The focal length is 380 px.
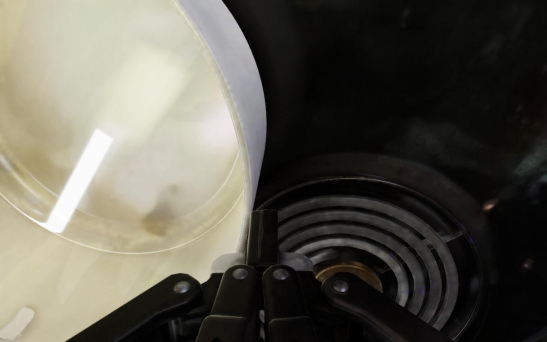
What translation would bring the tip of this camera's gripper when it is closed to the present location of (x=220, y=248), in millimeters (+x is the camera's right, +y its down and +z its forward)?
(-29, 23, 68)

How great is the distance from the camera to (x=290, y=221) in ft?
0.96

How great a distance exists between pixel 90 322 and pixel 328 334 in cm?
19.0

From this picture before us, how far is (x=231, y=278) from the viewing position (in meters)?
0.12

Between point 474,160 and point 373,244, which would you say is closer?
point 474,160

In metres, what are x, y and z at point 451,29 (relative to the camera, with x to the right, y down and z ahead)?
(0.107, -0.085, 0.228)

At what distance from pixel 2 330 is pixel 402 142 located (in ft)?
0.92

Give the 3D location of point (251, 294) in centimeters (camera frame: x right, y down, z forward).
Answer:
(-0.7, 3.7, 11.6)

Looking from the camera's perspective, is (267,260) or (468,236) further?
(468,236)

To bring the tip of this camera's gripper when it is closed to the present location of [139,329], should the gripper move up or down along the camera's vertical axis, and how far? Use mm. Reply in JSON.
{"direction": "down", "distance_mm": 18}

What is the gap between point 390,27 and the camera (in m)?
0.23

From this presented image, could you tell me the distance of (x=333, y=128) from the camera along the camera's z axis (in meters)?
0.27

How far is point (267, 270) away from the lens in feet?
0.41

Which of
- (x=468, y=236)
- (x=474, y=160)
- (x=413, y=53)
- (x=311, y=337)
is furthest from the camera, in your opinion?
(x=468, y=236)

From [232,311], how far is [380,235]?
0.649 feet

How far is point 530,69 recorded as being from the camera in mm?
231

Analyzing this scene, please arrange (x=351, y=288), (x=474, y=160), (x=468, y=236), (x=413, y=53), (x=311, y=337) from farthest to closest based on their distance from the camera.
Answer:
(x=468, y=236)
(x=474, y=160)
(x=413, y=53)
(x=351, y=288)
(x=311, y=337)

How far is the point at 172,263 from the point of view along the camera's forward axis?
27.6cm

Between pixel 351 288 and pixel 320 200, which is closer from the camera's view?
pixel 351 288

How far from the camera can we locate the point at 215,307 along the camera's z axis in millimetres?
111

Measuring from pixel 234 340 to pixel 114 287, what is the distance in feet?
0.68

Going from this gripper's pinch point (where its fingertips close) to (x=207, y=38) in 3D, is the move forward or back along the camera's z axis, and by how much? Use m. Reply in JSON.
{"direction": "back", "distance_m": 0.027}

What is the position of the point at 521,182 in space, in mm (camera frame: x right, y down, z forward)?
(170, 8, 261)

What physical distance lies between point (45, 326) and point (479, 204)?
30.3 centimetres

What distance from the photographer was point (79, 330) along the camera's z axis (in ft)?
0.79

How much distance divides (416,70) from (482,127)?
5.9 cm

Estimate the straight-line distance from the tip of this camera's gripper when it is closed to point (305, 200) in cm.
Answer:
11.7
